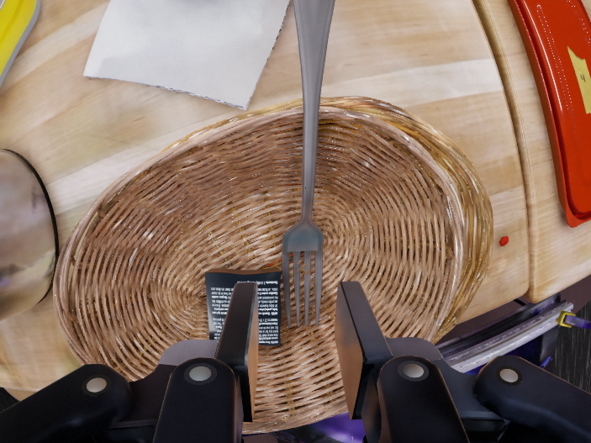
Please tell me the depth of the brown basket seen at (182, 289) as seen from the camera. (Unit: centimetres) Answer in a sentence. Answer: It's roughly 19.2 centimeters from the lens.
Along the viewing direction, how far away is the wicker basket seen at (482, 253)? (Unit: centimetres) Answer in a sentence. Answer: The camera is 14.7 centimeters from the wicker basket seen at (482, 253).
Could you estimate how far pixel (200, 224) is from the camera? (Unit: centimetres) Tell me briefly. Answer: About 19.2 centimeters.
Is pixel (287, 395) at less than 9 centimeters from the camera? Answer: nope
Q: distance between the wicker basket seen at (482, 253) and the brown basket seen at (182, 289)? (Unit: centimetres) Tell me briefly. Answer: Best guess: 17.9 centimeters.
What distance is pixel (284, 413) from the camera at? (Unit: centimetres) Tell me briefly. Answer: About 15.8 centimeters from the camera.
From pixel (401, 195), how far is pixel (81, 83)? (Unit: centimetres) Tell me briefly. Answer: Straight line: 24.9 centimeters.
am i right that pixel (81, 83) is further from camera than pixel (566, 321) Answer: nope
